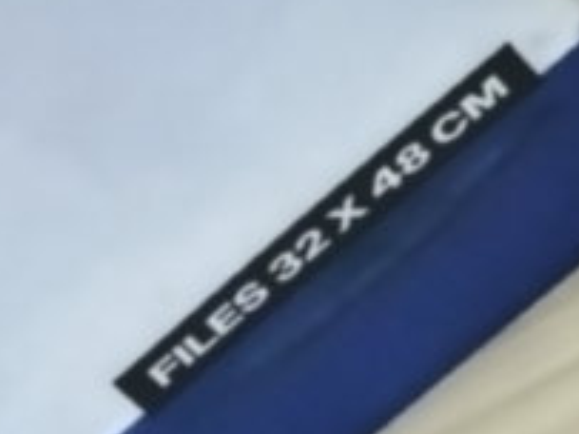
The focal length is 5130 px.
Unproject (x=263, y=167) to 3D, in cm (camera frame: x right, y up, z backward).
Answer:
(-0.7, 1.4, -139.0)

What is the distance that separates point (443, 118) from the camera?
1404 mm

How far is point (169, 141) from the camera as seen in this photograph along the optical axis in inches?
54.02

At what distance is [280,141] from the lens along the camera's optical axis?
1387 millimetres

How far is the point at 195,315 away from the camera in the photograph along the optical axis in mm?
1409

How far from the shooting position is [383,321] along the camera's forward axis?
56.70 inches

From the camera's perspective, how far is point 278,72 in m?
1.373

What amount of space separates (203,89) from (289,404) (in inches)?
4.66

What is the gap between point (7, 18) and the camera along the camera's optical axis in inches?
52.26

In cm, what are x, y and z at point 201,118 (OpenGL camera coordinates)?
(-2.4, 2.6, -137.2)

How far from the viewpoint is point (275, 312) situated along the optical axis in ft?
4.665

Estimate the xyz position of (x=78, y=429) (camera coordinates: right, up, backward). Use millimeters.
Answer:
(-58, -59, -1417)

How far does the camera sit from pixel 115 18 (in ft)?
4.401
